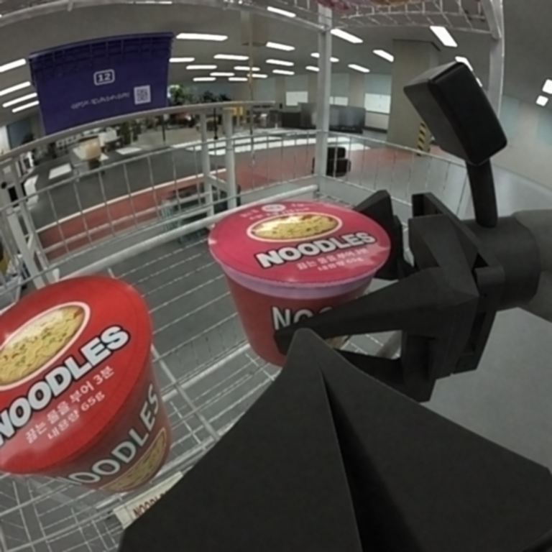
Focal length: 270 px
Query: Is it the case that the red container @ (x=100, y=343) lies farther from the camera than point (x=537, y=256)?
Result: No.
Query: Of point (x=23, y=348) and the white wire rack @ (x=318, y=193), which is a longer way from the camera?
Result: The white wire rack @ (x=318, y=193).
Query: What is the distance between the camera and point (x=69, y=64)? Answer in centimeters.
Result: 54.0 cm.
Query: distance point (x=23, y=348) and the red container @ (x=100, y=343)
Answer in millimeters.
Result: 37 mm.
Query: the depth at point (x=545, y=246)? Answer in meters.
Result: 0.094 m.
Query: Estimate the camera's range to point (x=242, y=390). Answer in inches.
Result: 30.3 in.
